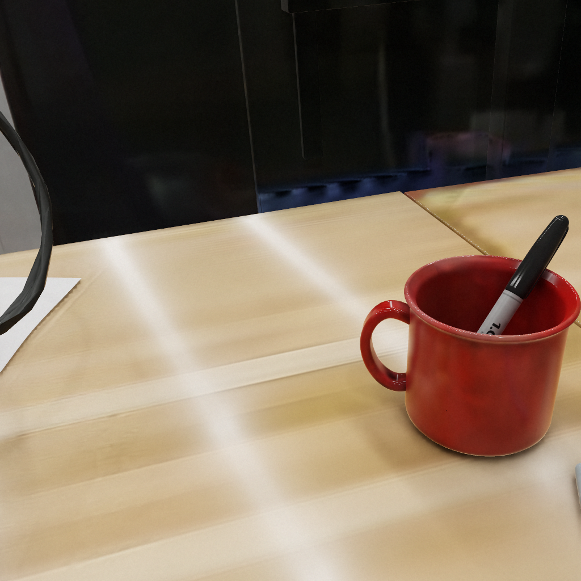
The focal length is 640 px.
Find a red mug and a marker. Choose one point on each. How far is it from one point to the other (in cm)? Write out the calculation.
Red mug: pixel (497, 398), depth: about 31.9 cm
Marker: pixel (506, 308), depth: about 34.7 cm
Difference across the image: about 4.6 cm
Depth difference = 34.7 - 31.9 = 2.8 cm
Total distance = sqrt(difference across the image^2 + depth difference^2) = sqrt(4.6^2 + 2.8^2) = 5.4 cm
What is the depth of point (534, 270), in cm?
34.5
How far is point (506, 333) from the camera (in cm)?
38.5
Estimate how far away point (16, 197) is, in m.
1.436
